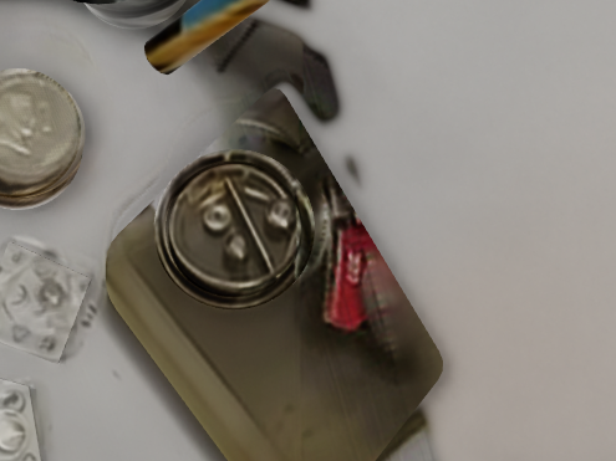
Question: Give me the range from the camera to the clear plastic square near [44, 310].
Answer: roughly 0.238 meters

Question: Checking: how far is the short round cylinder near [20, 142] from my camera right now?
Answer: roughly 0.233 meters

Question: How far into the scene is the olive tray near [271, 269], counting from the camera?
Answer: roughly 0.231 meters

Question: distance from camera to the surface at [178, 387]?
Answer: roughly 0.234 meters

Question: Depth estimate for the surface at [368, 251], please.
Answer: roughly 0.236 meters

Question: Please tell me the depth of the surface at [40, 168] as seen from the camera.
Answer: roughly 0.233 meters

Question: Estimate how far from the lens the surface at [61, 96] is.
Answer: roughly 0.233 meters

